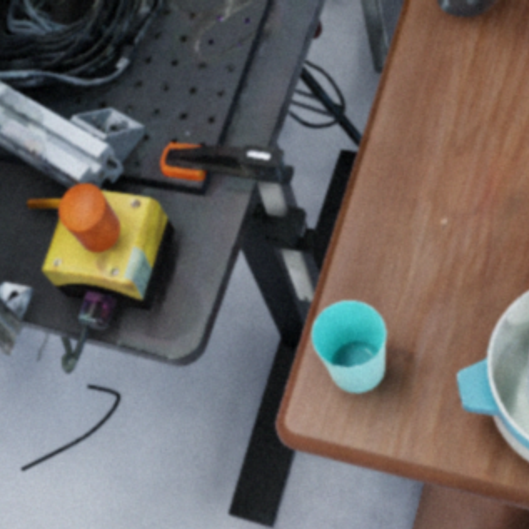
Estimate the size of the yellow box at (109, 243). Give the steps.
Real size: about 10.4 cm
Edge pixels: (88, 324), (123, 193)
Size in the image = sqrt((123 - 88)^2 + (324 - 193)^2) = 136 px
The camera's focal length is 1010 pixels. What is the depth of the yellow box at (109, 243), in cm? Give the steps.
Depth = focal length * real size / size in the image = 1010 * 10.4 / 136 = 77.2 cm
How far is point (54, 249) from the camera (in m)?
0.78
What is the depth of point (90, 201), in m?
0.72
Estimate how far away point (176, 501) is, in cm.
150.6
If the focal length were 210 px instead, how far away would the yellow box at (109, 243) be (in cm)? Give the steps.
Depth = focal length * real size / size in the image = 210 * 10.4 / 136 = 16.1 cm
